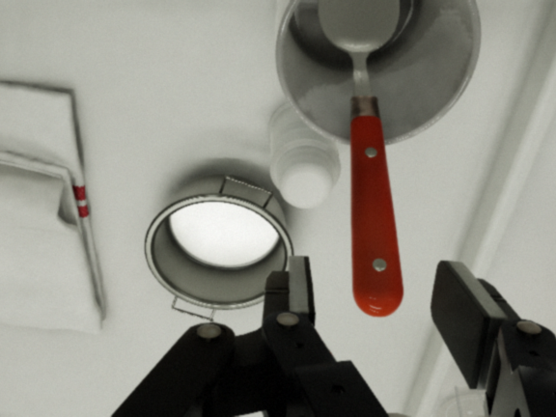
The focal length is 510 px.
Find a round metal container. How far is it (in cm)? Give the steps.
Position in the image: (197, 249)
Edges: (151, 271), (284, 217)
Apparent size = √((284 - 151)² + (271 - 217)²) = 144 px
Real size ≈ 9.8 cm
Distance from the camera = focal length · real size / apparent size = 510 · 9.8 / 144 = 34.7 cm
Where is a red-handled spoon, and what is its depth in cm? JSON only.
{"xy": [377, 270], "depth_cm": 18.0}
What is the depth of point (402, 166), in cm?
34.0
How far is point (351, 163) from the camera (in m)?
0.209
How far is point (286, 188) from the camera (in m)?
0.270
